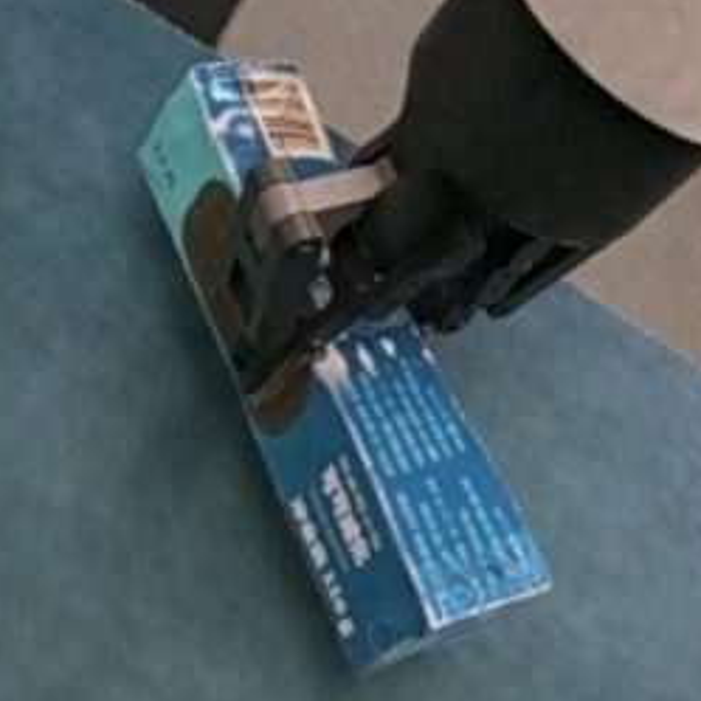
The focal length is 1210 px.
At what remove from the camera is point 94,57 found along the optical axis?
0.50 m

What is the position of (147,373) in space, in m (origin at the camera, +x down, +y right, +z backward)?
(0.008, -0.072, -0.429)

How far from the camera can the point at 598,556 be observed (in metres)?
0.49

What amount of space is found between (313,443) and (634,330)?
0.837 ft

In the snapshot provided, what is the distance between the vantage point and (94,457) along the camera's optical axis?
1.315ft

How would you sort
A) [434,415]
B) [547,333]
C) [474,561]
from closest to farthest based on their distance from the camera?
1. [474,561]
2. [434,415]
3. [547,333]

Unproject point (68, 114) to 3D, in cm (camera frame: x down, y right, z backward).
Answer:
(-9.1, -10.9, -47.4)

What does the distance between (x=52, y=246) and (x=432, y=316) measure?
0.14m

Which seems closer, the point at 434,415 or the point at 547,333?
the point at 434,415

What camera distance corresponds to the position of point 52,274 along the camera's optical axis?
43.1cm

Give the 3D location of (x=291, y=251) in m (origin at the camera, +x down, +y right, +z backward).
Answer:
(-0.024, -0.014, -0.295)

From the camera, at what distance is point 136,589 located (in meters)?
0.38

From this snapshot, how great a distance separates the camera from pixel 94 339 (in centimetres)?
42.5

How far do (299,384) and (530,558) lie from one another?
0.287ft

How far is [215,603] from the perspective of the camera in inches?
15.50

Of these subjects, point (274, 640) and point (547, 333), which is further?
point (547, 333)

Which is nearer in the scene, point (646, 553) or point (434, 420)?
point (434, 420)

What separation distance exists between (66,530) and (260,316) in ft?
0.36

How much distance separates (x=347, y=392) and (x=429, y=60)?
10.8 centimetres

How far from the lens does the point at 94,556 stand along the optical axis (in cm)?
38.3

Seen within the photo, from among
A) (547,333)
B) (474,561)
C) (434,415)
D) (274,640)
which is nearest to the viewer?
(474,561)

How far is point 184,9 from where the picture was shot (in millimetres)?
659

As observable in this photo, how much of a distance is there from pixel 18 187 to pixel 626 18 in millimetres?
268
